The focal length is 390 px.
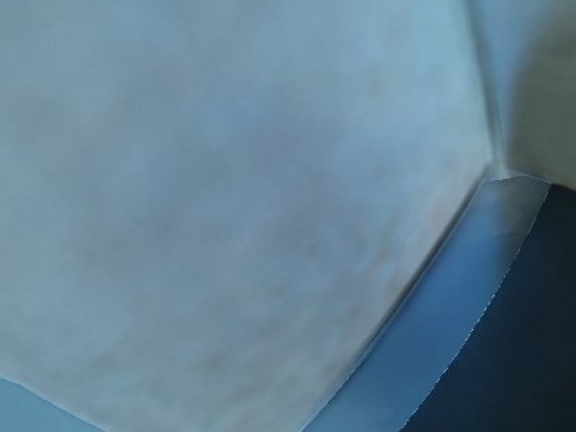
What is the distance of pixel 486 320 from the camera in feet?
0.400

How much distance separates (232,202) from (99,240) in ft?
0.089

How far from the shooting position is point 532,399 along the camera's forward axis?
0.099m

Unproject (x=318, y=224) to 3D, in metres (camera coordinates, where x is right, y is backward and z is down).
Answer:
(0.007, -0.097, 0.002)

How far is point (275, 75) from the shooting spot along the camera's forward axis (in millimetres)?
72

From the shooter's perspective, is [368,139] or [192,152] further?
[368,139]

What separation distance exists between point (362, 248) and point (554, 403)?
81mm

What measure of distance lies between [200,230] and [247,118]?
0.023m

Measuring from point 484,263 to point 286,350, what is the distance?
0.082 m

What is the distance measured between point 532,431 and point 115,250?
4.88 inches

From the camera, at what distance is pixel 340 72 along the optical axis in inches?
3.25

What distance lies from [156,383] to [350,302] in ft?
0.206

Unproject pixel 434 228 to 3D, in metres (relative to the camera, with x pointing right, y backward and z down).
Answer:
(0.054, -0.140, 0.006)

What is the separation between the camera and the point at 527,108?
0.119 metres

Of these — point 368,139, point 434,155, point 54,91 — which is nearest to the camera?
point 54,91

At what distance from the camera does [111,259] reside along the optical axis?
65 millimetres

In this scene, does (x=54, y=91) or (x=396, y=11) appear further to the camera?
(x=396, y=11)

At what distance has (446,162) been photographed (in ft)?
0.421

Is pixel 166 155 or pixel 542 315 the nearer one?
pixel 166 155

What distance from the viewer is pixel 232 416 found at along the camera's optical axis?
105mm

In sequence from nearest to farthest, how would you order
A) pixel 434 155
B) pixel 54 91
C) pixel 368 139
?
pixel 54 91
pixel 368 139
pixel 434 155

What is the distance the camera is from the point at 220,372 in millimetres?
94

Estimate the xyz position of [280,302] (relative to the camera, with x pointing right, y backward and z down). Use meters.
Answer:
(-0.002, -0.099, 0.022)
